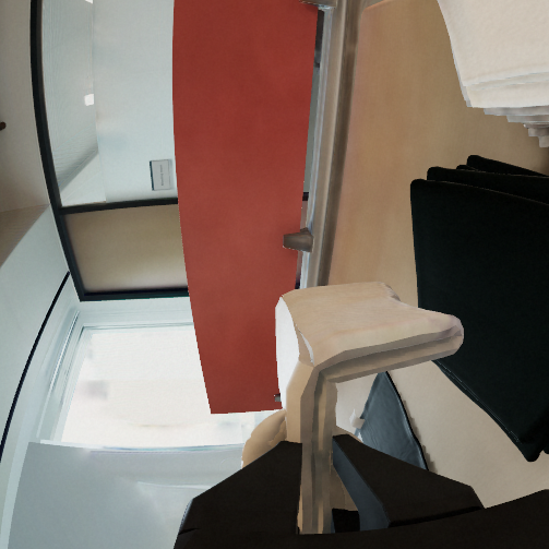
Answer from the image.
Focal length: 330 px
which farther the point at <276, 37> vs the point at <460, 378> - The point at <276, 37>
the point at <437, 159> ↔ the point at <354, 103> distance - 33.6 cm
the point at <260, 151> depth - 73.1 cm
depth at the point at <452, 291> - 22.1 cm
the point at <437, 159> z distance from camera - 37.0 cm
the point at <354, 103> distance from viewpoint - 62.4 cm
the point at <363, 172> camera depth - 61.0 cm
